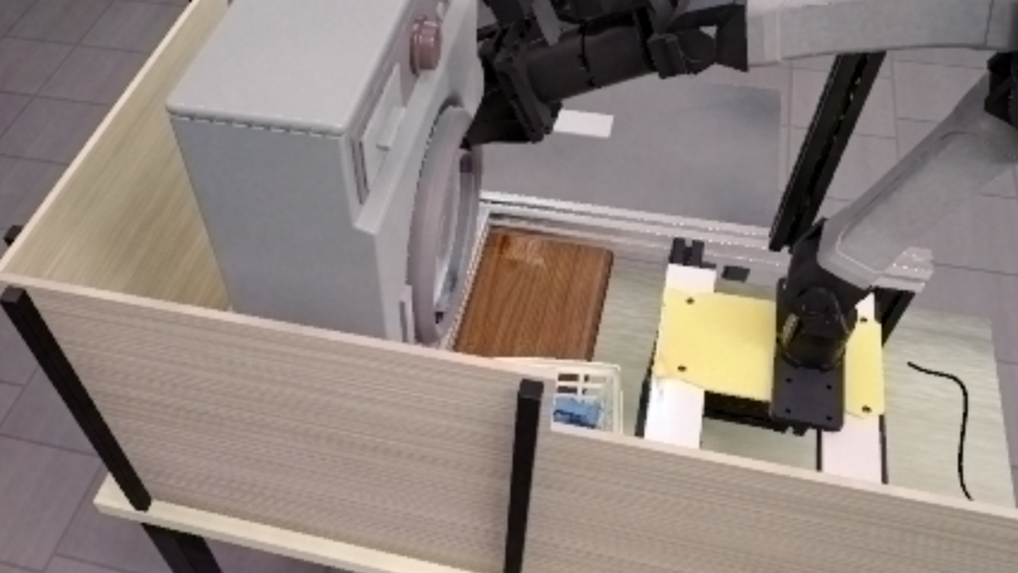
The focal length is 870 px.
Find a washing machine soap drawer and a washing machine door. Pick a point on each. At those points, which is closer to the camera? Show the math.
Washing machine soap drawer: at (372, 135), depth: about 66.7 cm
Washing machine door: at (449, 224), depth: about 96.8 cm
Depths: 66.7 < 96.8
Closer to the camera: washing machine soap drawer
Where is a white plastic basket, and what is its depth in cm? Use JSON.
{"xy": [614, 375], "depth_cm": 99.9}
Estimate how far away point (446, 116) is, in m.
0.845
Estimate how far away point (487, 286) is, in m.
1.163
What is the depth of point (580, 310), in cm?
113.0
